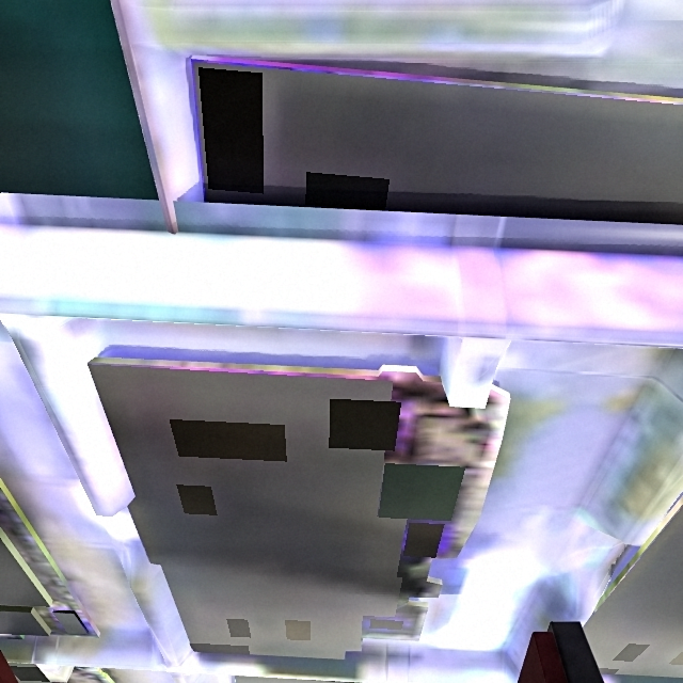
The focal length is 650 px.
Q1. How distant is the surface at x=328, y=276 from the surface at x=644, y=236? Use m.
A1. 0.036

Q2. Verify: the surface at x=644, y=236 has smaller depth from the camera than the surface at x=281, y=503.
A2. yes

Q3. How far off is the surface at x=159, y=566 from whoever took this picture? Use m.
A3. 0.116

